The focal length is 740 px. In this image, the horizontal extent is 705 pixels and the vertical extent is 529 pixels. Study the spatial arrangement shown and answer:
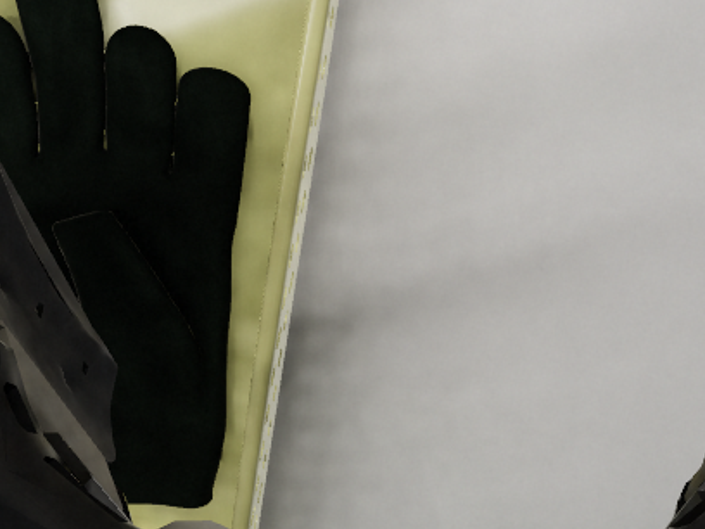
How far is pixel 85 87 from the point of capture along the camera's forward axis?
0.255 meters

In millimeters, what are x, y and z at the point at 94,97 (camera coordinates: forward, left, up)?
(257, 88, 57)

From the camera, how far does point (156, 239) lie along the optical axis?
0.268 meters

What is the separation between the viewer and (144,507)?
1.044 ft

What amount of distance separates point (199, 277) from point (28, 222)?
160 mm

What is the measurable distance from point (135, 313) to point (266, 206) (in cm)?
6.1

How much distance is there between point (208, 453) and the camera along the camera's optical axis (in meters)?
0.297

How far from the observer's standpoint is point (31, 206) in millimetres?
269

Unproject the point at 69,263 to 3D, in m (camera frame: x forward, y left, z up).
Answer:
(0.267, 0.100, 0.000)

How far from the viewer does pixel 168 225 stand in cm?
26.6

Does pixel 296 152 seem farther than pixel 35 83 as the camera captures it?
No

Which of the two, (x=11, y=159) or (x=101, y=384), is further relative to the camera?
(x=11, y=159)

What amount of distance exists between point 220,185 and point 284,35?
0.056 m

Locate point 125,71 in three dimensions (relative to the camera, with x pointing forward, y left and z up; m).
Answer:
(0.253, 0.076, 0.065)

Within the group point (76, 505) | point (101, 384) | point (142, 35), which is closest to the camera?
point (76, 505)

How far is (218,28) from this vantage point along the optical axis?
253 millimetres

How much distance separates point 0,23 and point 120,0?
0.129 ft

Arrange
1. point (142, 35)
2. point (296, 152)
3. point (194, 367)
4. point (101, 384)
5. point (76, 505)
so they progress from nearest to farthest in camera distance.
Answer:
1. point (76, 505)
2. point (101, 384)
3. point (296, 152)
4. point (142, 35)
5. point (194, 367)

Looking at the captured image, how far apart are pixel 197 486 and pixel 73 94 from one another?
16.0 centimetres

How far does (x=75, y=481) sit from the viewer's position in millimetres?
71

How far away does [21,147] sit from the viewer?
0.264m

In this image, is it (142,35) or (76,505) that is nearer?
(76,505)
